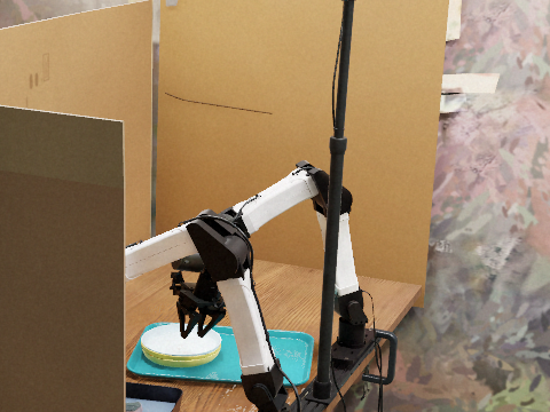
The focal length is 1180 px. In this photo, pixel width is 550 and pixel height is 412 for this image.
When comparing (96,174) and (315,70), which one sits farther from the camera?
(315,70)

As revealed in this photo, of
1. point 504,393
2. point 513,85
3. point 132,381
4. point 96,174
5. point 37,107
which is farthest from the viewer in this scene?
point 504,393

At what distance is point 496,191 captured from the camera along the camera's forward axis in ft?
10.295

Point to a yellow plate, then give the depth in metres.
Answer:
(193,364), 2.662 metres

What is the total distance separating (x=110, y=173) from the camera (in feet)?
5.331

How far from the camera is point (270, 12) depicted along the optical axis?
3205 millimetres

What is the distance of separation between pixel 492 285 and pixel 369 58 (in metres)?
0.697

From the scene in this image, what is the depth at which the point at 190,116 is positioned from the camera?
3.365 m

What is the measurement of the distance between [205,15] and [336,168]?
3.479 ft

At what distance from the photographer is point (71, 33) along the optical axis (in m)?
2.886

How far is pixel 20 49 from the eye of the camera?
2.683 meters

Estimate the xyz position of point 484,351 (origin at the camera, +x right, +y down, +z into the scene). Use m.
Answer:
(0.577, 0.403, 3.267)

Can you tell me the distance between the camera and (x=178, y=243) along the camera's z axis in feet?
7.268

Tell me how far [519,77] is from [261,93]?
70.4 centimetres

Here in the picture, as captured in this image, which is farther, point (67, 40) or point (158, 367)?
point (67, 40)

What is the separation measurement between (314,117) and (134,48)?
521mm

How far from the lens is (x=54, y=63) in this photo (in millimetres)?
2830

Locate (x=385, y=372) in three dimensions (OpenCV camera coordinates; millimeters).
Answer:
(316, 477, 3388)
